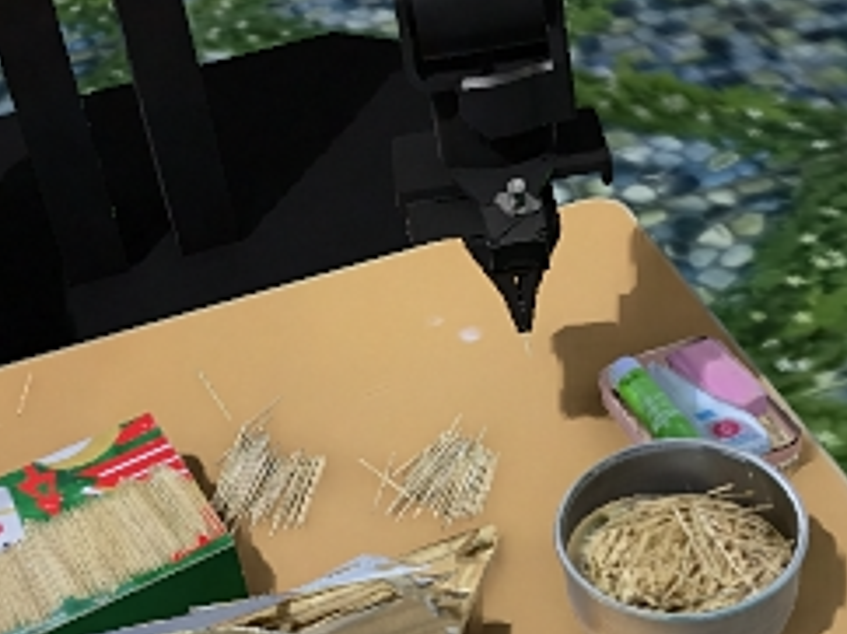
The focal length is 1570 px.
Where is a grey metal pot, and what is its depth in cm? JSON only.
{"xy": [698, 460], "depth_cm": 77.8}
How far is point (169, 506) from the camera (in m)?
0.787
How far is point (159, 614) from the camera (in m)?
0.759
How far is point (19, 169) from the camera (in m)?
1.467
